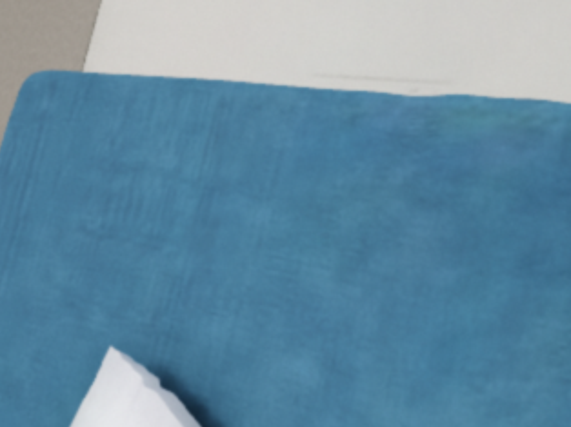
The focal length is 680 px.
sensor-to-surface at (55, 20) distance:
150 cm
more distant of the surface at (188, 424) / the surface at (79, 17):
the surface at (79, 17)
the surface at (110, 382) camera distance:
25 cm
the surface at (188, 424) distance from the surface at (79, 17):
137 cm
distance between the surface at (55, 20) and the surface at (110, 382):
139 cm
